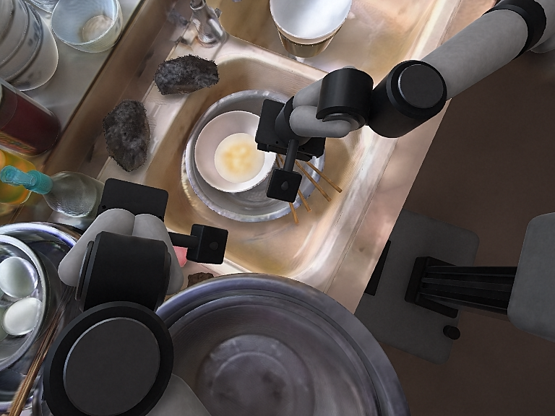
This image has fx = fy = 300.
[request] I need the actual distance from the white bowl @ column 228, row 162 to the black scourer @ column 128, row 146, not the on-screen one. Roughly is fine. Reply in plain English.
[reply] The 3D distance between the white bowl @ column 228, row 162 and the black scourer @ column 128, row 146 comes to 20 cm.
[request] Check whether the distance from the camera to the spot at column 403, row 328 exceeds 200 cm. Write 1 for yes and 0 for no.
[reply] 0
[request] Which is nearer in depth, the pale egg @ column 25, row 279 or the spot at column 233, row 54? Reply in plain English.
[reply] Looking at the pale egg @ column 25, row 279 and the spot at column 233, row 54, the camera sits closer to the pale egg @ column 25, row 279.
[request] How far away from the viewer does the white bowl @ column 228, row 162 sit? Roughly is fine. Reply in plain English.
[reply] In this image, the depth of the white bowl @ column 228, row 162 is roughly 62 cm.
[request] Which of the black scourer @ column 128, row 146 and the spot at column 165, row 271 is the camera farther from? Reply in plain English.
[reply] As for the black scourer @ column 128, row 146 and the spot at column 165, row 271, the farther away is the black scourer @ column 128, row 146.
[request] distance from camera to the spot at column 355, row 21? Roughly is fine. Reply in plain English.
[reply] The spot at column 355, row 21 has a depth from the camera of 72 cm.
